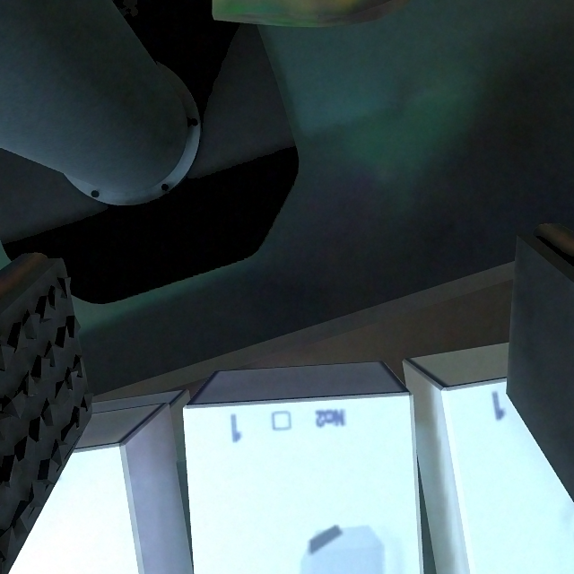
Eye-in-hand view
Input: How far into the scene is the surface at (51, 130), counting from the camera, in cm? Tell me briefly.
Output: In this image, the depth of the surface at (51, 130) is roughly 53.2 centimetres.
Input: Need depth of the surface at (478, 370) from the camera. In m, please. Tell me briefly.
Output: From the lens, the surface at (478, 370) is about 0.137 metres away.
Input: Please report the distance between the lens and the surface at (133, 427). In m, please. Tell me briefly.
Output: From the viewpoint of this photo, the surface at (133, 427) is 0.145 metres away.
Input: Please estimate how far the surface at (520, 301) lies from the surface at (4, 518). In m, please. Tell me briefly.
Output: Measured point to point, the surface at (520, 301) and the surface at (4, 518) are 0.067 metres apart.
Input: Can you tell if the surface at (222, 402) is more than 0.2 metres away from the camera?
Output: no
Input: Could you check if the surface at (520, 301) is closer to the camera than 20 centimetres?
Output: yes
